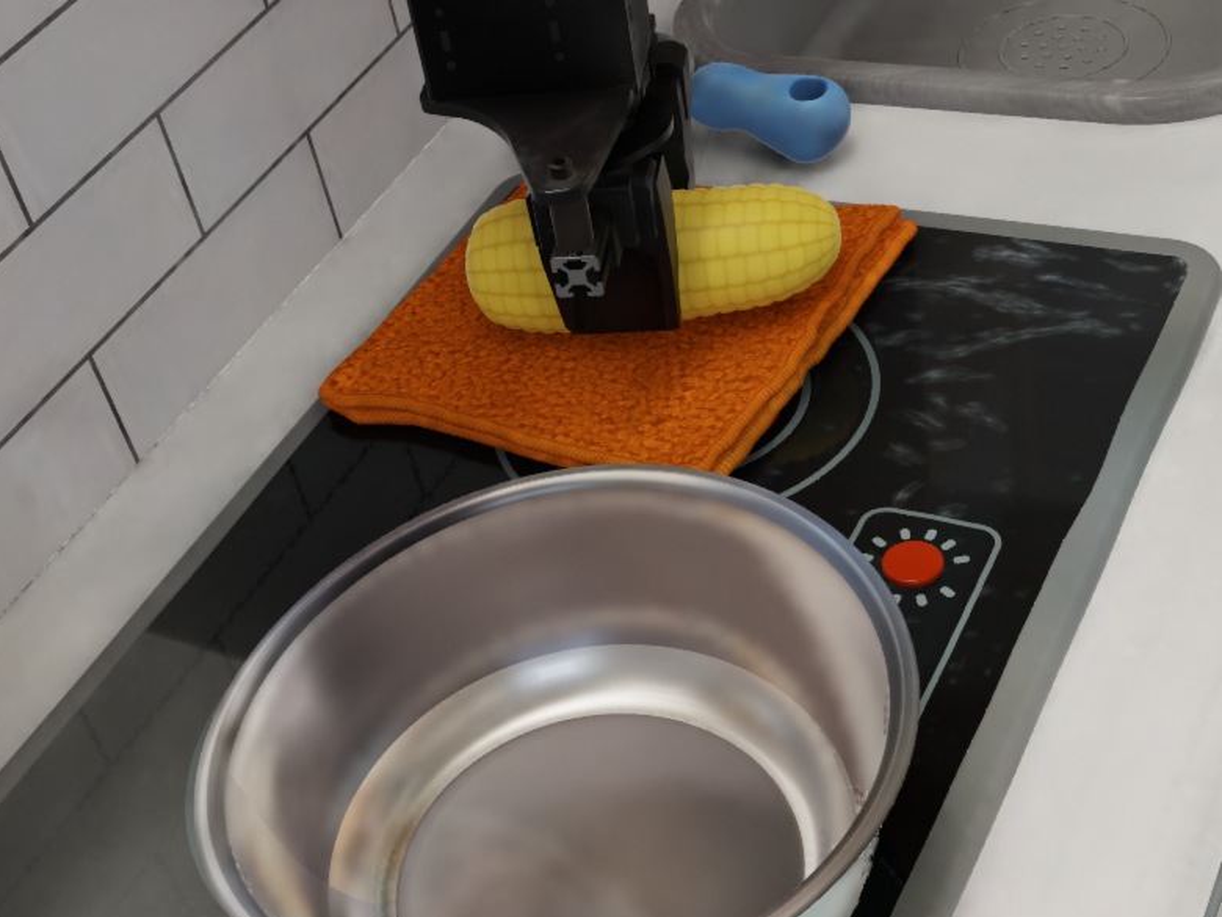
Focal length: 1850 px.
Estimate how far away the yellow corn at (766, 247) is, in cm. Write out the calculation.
Physical size ~ 3.7 cm
Opposite edges: (678, 255), (840, 242)
Size in the image = sqrt((840 - 678)**2 + (255 - 242)**2) = 163 px
Depth = focal length * physical size / size in the image = 1850 * 3.7 / 163 = 42.0 cm
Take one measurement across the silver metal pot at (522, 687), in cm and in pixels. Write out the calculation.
Physical size ~ 11.9 cm
Opposite edges: (207, 733), (916, 733)
Size in the image = 916 - 207 = 709 px
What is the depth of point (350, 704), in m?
0.353
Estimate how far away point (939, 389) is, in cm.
41.3
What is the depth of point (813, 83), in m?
0.492
